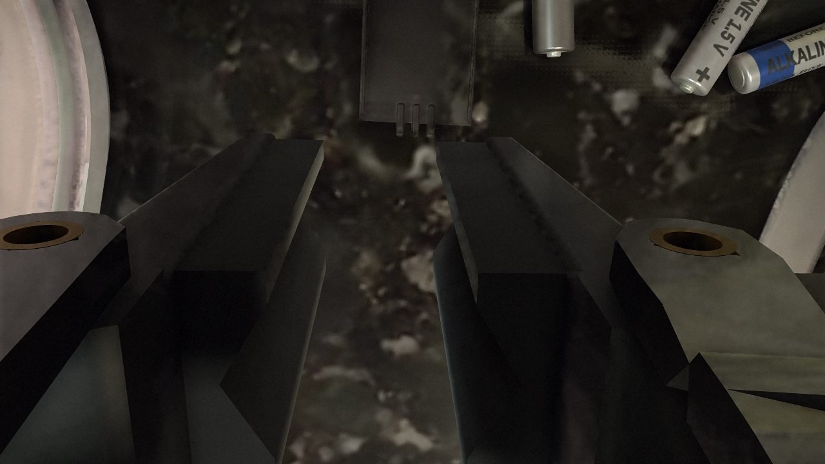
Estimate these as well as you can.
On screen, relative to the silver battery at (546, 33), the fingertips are lower.
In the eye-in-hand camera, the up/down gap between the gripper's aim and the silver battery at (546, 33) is 0.023 meters up.
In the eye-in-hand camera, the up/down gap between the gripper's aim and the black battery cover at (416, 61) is 0.016 meters up.
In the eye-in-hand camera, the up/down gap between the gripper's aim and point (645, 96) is 0.006 meters up.
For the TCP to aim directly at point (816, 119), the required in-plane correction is 0.116 meters to the right and 0.000 meters up.
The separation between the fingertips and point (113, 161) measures 0.104 meters.
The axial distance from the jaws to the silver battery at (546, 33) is 0.071 meters.
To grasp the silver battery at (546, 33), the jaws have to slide right.
